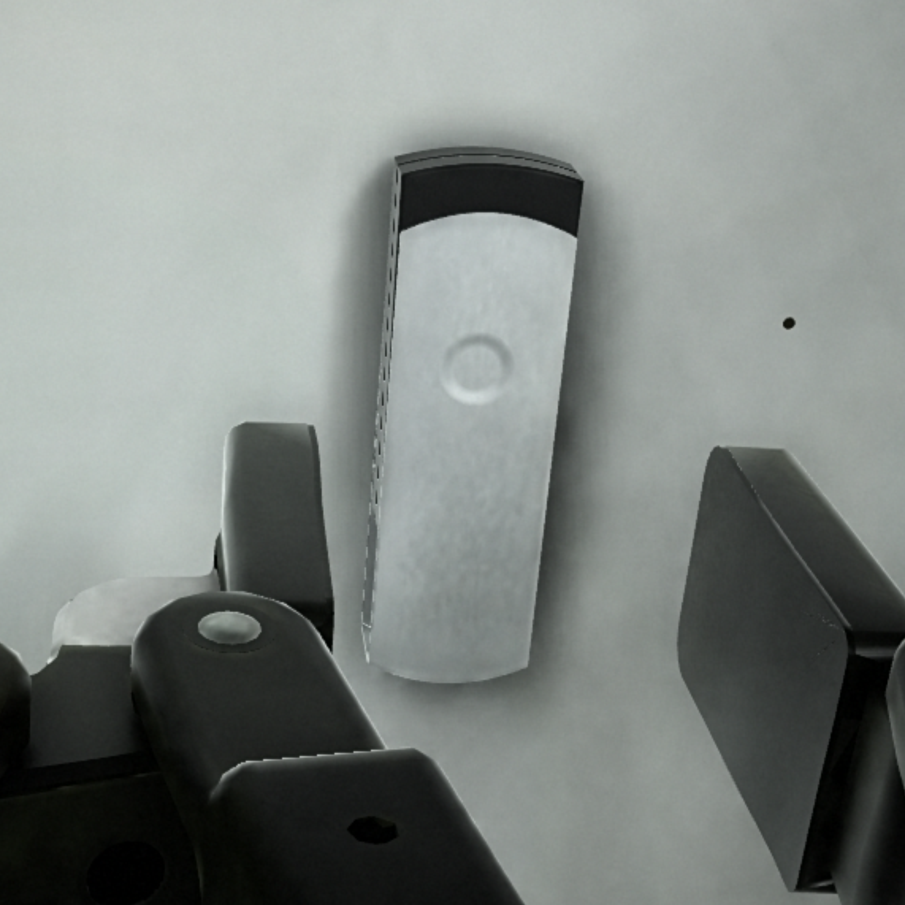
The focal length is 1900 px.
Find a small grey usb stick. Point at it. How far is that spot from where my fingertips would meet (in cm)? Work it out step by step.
Where the fingertips would meet: at (496, 530), depth ≈ 16.7 cm
Small grey usb stick: at (439, 473), depth ≈ 18.9 cm
Ahead = object depth - fingertip depth = 18.9 - 16.7 = 2.2 cm
Right of the fingertips ≈ -0.4 cm
Down from the fingertips ≈ -0.6 cm
Total distance = √(ahead² + right² + down²) = √(2.2² + (-0.4)² + (-0.6)²) = 2.3 cm
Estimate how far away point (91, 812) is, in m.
0.114
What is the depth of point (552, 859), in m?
0.222
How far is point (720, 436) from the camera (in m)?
0.200
